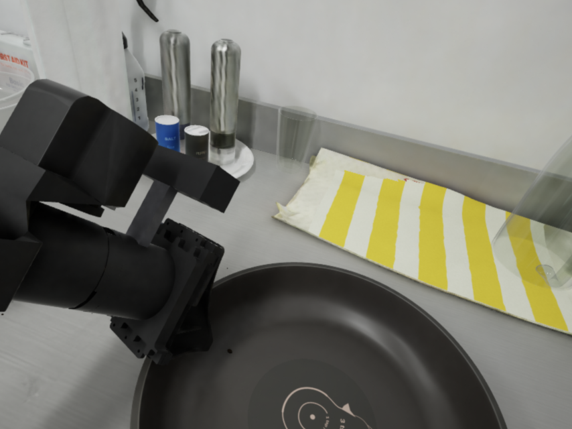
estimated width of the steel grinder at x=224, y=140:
48 mm
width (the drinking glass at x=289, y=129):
63 mm
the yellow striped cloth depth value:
684 mm
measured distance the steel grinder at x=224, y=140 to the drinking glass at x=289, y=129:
124 mm
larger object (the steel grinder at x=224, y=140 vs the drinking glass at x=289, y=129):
The steel grinder
